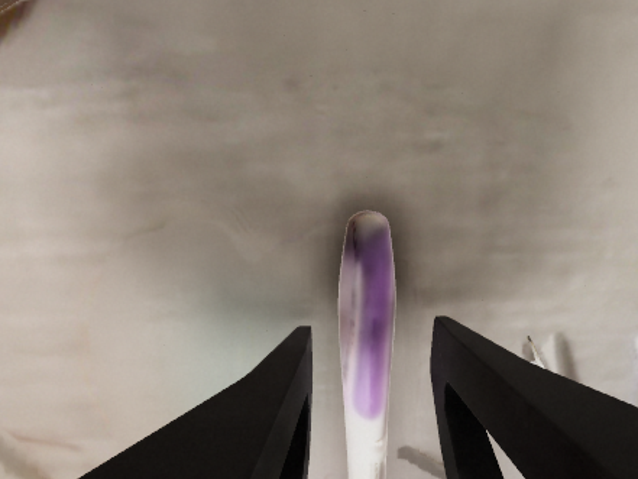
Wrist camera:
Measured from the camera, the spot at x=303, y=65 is 102mm away.
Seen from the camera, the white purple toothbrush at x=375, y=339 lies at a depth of 112mm.
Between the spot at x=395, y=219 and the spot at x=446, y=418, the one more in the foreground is the spot at x=446, y=418.
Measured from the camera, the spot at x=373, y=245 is 106mm away.
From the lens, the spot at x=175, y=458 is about 52mm away.
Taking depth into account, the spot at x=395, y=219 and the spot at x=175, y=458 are 76mm apart.
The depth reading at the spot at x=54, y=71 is 104mm.
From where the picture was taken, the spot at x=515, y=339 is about 128mm away.
